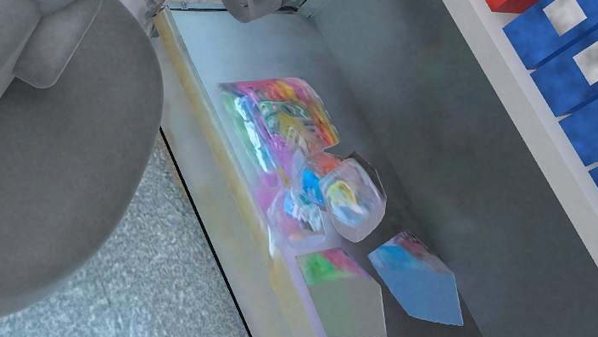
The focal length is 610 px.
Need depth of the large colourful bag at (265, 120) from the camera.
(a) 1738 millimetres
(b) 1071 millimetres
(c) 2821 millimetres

b

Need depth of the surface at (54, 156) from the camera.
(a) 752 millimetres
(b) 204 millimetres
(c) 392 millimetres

a

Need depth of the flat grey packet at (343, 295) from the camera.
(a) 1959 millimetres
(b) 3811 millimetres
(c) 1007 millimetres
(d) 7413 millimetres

c

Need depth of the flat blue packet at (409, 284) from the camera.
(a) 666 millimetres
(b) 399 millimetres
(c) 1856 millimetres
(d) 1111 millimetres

d

